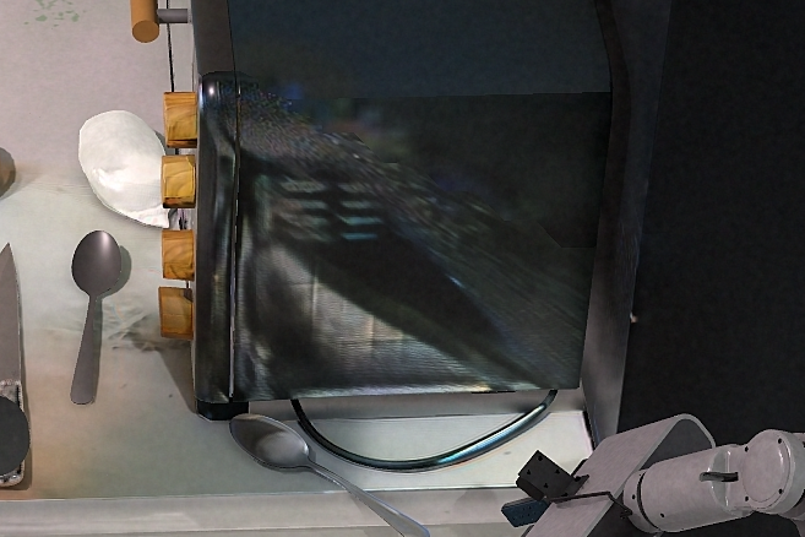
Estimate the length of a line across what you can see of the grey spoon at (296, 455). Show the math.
Actual size ≈ 16.4 cm
Opposite edges: (231, 420), (406, 515)
Size in the image = sqrt((406 - 231)^2 + (515 - 420)^2) = 199 px
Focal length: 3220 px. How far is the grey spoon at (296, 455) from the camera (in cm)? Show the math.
Depth = focal length * actual size / size in the image = 3220 * 16.4 / 199 = 265.4 cm
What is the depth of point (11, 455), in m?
1.655
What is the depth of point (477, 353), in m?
2.574
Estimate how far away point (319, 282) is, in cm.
251.7
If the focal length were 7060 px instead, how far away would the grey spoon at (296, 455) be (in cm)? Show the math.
Depth = focal length * actual size / size in the image = 7060 * 16.4 / 199 = 581.8 cm
